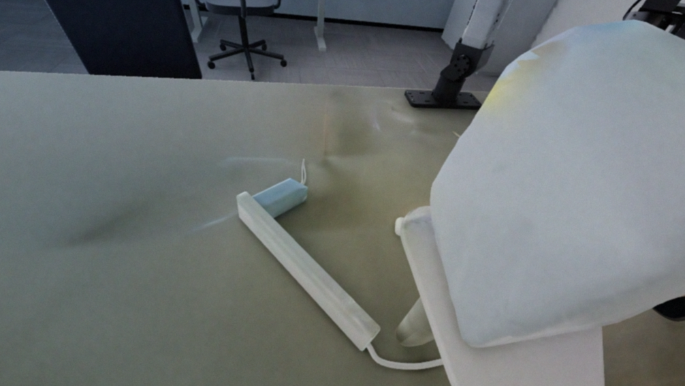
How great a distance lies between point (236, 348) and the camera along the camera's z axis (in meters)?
0.29

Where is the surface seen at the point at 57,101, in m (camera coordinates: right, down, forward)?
(-0.553, -0.178, 0.517)

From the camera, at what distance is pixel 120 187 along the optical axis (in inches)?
15.90

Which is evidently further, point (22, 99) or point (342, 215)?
point (22, 99)

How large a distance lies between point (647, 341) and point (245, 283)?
1.734 ft

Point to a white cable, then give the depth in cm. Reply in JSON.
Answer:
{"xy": [401, 365], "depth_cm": 28.2}

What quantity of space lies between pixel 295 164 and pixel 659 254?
1.468 feet

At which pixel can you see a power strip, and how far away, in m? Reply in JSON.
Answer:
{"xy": [318, 282], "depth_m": 0.296}

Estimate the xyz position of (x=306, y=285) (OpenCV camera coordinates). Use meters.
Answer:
(-0.044, 0.112, 0.324)

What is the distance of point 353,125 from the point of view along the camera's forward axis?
0.58 meters

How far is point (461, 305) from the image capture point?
183 mm

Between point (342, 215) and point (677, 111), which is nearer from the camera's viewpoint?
point (677, 111)

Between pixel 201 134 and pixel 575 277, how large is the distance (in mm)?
559

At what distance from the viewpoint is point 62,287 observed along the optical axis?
30.5 cm

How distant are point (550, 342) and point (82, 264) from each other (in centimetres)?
48.6

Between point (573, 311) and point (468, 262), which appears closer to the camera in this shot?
point (573, 311)

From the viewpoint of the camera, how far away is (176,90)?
59.1cm

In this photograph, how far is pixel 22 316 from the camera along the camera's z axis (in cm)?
28.2

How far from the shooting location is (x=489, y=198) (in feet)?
0.52
